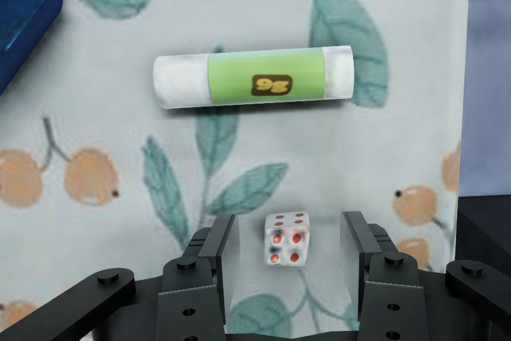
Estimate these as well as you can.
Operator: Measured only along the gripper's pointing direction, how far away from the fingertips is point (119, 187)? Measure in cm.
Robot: 2.1 cm along the approach axis.
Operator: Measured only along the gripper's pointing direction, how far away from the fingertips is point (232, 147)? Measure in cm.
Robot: 2.1 cm along the approach axis.
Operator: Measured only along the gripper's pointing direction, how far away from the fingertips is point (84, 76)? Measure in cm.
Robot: 2.1 cm along the approach axis.
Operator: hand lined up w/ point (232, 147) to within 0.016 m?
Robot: no
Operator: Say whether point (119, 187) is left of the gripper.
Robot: yes
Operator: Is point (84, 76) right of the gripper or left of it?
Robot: Left, no doubt.
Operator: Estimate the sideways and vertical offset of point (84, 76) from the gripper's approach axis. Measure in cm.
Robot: You'd move 7.5 cm left and 5.8 cm up.
